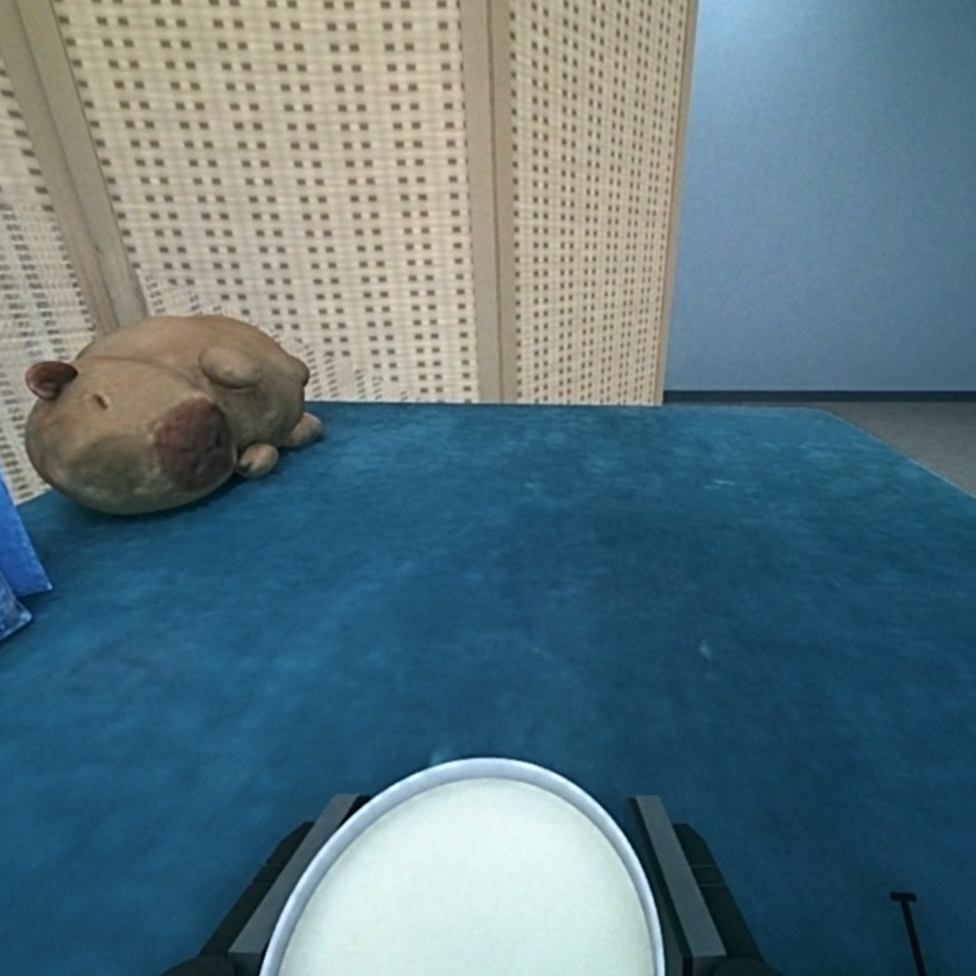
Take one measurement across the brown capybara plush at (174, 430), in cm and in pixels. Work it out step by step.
True size ≈ 13.3 cm
Opposite edges: (134, 321), (200, 497)
Size in the image = √((200 − 134)² + (497 − 321)²) = 188 px
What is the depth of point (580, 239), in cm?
80.8
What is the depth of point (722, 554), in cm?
30.8
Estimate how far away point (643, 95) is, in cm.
83.6
